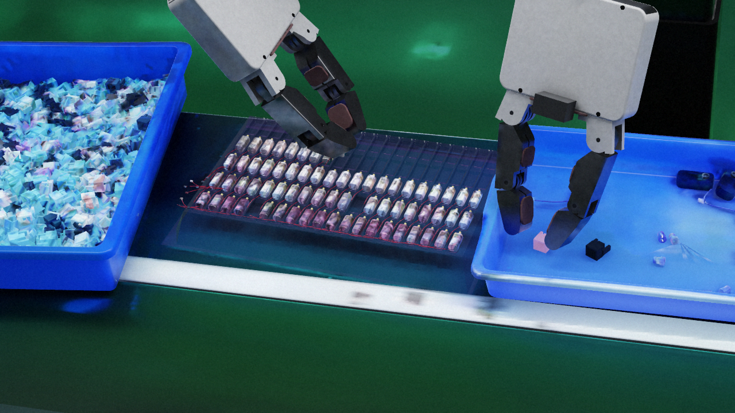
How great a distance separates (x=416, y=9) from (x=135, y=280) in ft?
6.71

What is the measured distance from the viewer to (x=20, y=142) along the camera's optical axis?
1.97 m

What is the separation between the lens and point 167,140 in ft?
6.58

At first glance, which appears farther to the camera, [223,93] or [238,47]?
[223,93]

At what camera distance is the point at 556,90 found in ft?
5.60

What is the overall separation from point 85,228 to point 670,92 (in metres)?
0.88

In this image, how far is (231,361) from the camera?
66.32 inches

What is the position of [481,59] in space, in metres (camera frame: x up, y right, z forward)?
(0.334, 0.259, 3.532)

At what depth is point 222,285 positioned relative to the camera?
5.843ft

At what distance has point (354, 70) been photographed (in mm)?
3536

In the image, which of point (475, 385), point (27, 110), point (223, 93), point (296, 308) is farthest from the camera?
point (223, 93)

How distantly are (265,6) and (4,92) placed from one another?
1.532 feet

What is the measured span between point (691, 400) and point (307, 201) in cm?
52.7

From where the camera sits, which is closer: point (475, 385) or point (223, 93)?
point (475, 385)

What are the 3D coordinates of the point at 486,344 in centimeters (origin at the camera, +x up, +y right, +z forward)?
(-14.9, 12.9, 167.7)

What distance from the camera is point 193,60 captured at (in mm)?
3618

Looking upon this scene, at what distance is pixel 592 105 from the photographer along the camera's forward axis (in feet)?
5.54

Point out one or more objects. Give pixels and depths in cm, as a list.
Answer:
- white rail (527, 320): 169.7 cm
